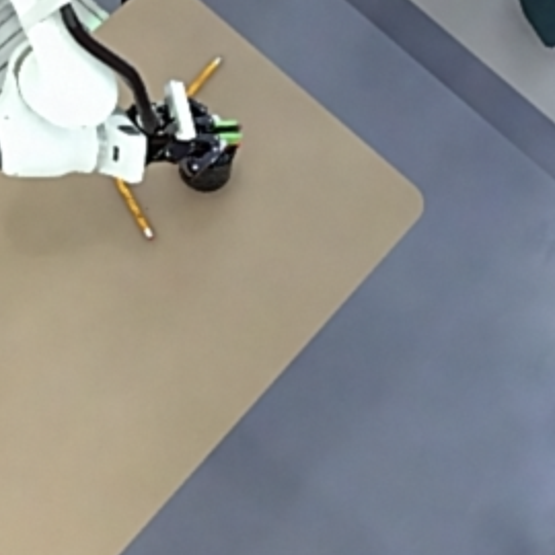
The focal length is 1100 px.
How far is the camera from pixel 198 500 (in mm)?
2502

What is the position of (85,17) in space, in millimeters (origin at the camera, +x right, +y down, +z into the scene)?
(-337, -460, 1965)

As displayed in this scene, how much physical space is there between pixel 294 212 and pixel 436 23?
1.36 meters

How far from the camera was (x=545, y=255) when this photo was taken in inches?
109.56

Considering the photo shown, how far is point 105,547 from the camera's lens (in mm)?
1591

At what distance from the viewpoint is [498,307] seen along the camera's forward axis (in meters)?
2.73

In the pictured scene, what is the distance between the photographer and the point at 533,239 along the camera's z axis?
2.79 metres

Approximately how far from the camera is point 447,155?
9.273ft

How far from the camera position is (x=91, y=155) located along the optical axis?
57.60 inches

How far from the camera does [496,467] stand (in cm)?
260.9

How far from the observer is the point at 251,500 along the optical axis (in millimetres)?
2516

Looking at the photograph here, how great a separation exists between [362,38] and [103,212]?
1.37 metres

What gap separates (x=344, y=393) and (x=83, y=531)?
3.640 feet

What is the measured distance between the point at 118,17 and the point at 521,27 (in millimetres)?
1496

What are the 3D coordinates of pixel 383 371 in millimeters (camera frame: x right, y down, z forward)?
(256, 225, 2641)

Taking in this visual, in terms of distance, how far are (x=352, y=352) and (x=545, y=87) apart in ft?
3.05

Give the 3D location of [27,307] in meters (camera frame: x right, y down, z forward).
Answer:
(-0.367, 0.043, 1.673)
